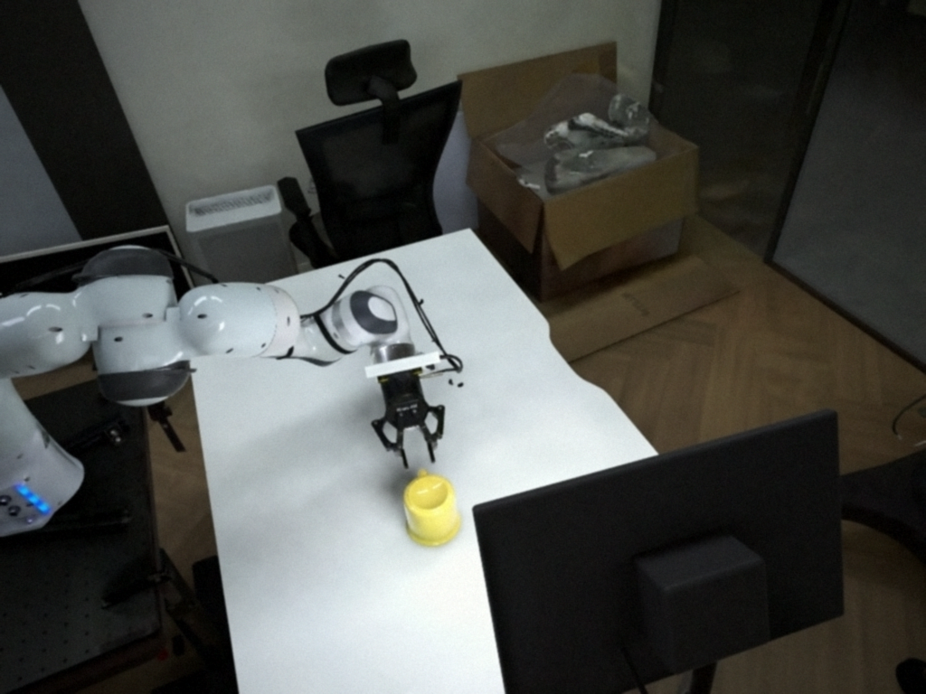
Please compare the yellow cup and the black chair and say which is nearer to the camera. The yellow cup
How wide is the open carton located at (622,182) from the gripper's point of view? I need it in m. 0.94 m
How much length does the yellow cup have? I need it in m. 0.12 m
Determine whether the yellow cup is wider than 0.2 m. No
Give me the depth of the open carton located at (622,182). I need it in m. 2.52 m
